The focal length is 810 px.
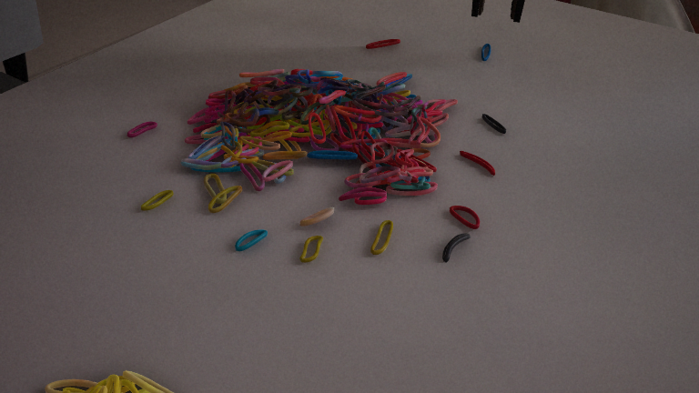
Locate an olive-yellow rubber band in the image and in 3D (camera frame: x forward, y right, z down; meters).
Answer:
(168,195), at (0.403, -0.090, -0.001)

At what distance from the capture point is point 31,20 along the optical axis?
3.896ft

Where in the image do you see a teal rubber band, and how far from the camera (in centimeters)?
(264, 233), 38.0 centimeters

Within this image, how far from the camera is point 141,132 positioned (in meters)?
0.45

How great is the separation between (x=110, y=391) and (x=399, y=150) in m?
0.21

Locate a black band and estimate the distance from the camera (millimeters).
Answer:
(459, 237), 382 millimeters

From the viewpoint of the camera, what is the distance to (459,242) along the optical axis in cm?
38.1

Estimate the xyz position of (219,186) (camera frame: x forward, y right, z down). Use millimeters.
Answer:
(411, -66, -5)

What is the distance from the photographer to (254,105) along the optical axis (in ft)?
1.58

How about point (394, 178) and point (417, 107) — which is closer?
point (394, 178)

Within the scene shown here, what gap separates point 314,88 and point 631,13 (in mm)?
529

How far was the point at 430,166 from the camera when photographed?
1.429 ft

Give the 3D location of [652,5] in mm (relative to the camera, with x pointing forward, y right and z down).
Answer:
(879, 328, -207)

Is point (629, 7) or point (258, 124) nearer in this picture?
point (258, 124)

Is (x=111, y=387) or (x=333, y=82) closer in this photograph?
(x=111, y=387)

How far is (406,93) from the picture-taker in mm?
487

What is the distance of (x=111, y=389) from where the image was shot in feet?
0.97

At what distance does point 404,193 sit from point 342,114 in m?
0.07

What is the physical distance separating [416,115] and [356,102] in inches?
1.45

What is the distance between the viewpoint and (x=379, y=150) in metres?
0.44
